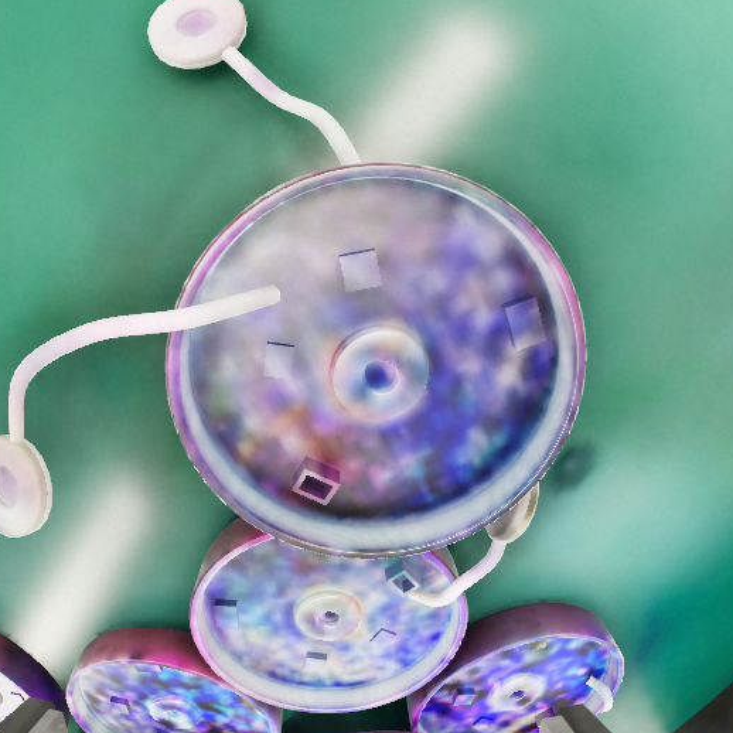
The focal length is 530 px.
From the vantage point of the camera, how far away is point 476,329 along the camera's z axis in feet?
0.26

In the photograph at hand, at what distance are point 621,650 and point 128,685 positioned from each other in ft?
0.47

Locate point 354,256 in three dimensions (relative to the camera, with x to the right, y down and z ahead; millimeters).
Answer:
(-2, -15, 71)

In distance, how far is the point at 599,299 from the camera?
10.0 centimetres

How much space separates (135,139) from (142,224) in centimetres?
1.6

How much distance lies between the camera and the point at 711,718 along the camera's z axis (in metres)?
0.20

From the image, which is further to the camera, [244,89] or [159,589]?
[159,589]

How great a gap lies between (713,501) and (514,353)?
0.295ft

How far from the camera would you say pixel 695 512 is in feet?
0.39

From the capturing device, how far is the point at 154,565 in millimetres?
111

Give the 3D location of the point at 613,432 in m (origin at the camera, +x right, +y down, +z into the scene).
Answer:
(0.055, 0.014, 0.110)

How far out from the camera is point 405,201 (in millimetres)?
71

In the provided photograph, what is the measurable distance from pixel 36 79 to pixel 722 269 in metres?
0.15

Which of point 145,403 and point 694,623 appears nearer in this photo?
point 145,403

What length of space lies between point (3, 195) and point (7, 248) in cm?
1.1

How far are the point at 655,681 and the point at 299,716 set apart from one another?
12.0 centimetres

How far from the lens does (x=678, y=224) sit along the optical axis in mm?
97

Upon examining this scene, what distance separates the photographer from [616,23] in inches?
3.29

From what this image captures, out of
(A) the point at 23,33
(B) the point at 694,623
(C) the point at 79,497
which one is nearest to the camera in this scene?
(A) the point at 23,33

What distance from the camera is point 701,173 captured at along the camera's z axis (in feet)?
0.31

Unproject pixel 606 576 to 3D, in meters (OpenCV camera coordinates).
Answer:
(0.064, 0.054, 0.123)

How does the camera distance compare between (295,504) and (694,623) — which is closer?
(295,504)

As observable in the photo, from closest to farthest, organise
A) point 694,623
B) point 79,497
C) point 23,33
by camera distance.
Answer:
point 23,33 < point 79,497 < point 694,623
